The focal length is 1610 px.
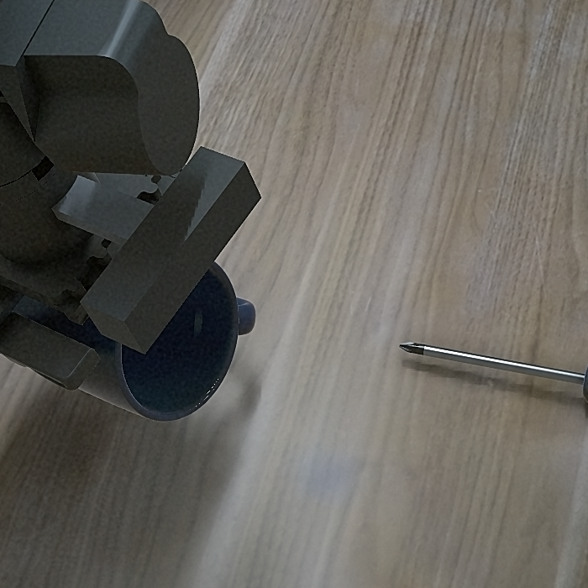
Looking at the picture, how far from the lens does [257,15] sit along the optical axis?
1.06 m

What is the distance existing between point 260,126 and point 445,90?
12.1 centimetres

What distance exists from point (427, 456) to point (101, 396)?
180mm

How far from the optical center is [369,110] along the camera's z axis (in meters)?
1.01

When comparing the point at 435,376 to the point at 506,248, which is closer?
the point at 435,376

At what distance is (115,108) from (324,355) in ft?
0.96

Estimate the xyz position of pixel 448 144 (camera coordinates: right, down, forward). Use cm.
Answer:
(9.5, -9.2, 99.2)

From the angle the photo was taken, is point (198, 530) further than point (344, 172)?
No

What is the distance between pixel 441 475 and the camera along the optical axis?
843 mm

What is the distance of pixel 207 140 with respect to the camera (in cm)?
99.4

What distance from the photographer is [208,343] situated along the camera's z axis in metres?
0.83

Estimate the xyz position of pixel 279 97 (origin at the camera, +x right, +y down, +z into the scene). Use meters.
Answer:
(-0.009, -0.125, 1.018)

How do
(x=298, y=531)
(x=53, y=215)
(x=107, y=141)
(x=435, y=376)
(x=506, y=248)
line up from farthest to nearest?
(x=506, y=248) > (x=435, y=376) > (x=298, y=531) > (x=53, y=215) > (x=107, y=141)

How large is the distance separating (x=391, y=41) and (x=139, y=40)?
0.44 meters

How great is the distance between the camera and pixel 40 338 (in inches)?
29.12

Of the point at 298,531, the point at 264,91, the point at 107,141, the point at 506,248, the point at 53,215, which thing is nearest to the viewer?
the point at 107,141

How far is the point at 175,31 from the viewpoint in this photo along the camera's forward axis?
1.05 meters

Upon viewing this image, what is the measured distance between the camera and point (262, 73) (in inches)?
40.59

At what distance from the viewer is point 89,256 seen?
2.390ft

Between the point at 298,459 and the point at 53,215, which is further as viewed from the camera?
the point at 298,459

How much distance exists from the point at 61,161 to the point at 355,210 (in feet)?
1.07

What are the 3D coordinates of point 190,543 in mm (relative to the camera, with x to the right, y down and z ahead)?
(-53, 127, 818)

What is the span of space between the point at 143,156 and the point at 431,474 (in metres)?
0.29
